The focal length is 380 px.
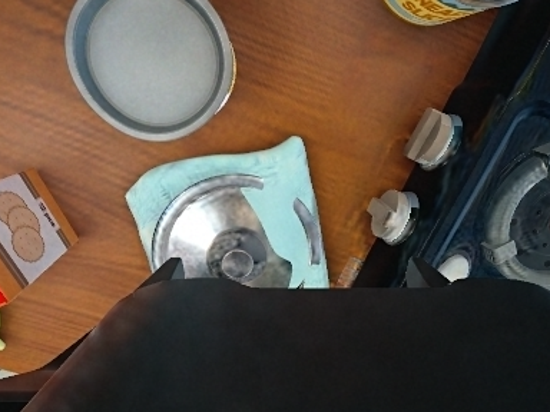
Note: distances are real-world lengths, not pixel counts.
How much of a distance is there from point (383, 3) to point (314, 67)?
0.049 m

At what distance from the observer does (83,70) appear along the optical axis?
0.157m

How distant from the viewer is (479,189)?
0.196m

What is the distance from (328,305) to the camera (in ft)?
0.095

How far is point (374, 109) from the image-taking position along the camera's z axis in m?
0.221

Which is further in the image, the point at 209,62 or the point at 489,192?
the point at 489,192

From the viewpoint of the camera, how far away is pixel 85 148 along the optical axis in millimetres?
217

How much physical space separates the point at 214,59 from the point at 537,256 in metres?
0.201

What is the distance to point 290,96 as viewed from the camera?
0.215 m

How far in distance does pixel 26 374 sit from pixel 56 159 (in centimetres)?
16.1

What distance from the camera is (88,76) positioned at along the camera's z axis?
159 mm

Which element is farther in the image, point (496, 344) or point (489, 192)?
point (489, 192)

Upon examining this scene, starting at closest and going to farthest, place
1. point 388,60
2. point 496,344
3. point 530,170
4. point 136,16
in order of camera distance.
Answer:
point 496,344, point 136,16, point 530,170, point 388,60

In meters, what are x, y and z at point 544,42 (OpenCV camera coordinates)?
(0.126, -0.076, 0.174)

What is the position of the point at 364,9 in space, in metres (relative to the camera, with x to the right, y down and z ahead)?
(0.049, -0.106, 0.204)

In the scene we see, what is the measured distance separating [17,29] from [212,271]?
0.537 feet

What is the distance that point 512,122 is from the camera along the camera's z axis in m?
0.185
